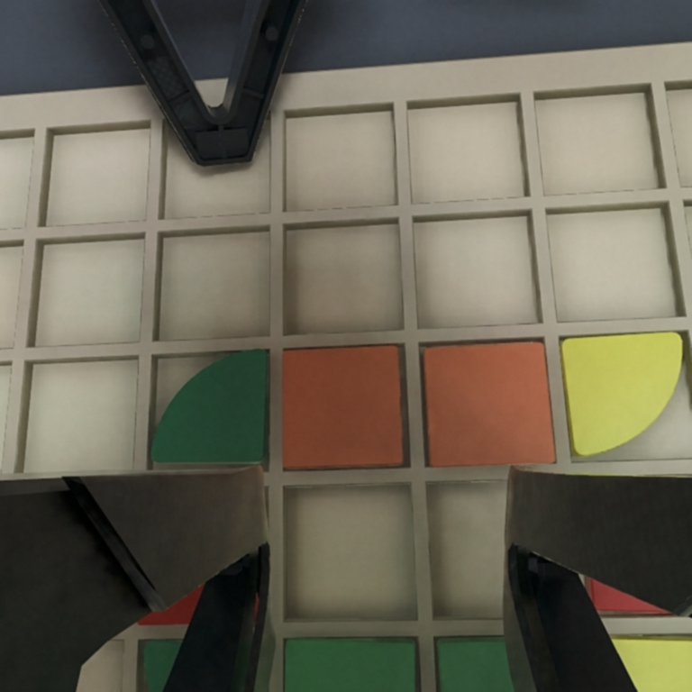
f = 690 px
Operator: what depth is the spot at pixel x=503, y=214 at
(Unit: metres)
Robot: 0.157 metres
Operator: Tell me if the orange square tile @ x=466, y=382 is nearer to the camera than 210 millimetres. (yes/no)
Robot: yes
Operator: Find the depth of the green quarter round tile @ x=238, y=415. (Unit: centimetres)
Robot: 14.8 centimetres
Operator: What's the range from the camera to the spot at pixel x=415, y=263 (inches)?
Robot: 6.2 inches
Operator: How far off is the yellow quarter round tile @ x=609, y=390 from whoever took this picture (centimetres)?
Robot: 14.2 centimetres
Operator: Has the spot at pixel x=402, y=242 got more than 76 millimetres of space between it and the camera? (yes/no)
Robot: yes
